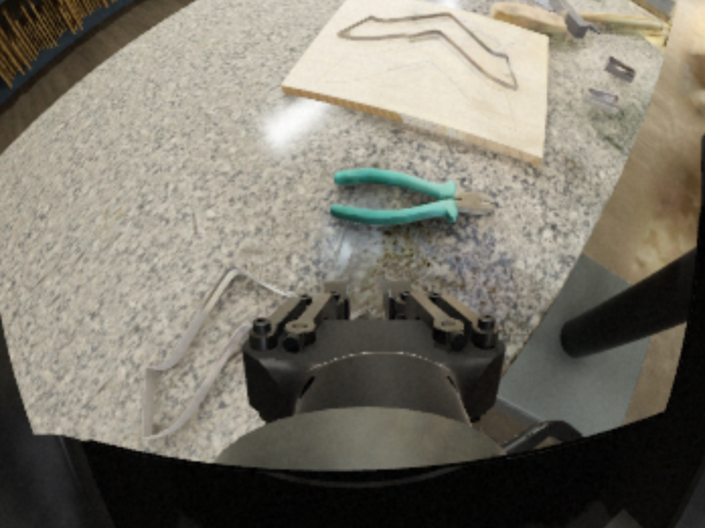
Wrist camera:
1. Please tell me the depth of the light wooden board @ (396,77) as seen from the camera.
43.2 cm.
2. Who's closer to the camera, the brown block @ (556,31) or the green handled pliers @ (444,207)?
The green handled pliers.
3. Tell me how far into the scene the bent metal strip @ (144,415) sits, measured from the camera.
29.8 cm.
4. How far is the spot at pixel (37,304) from where the picture was taken?
35.3 cm.
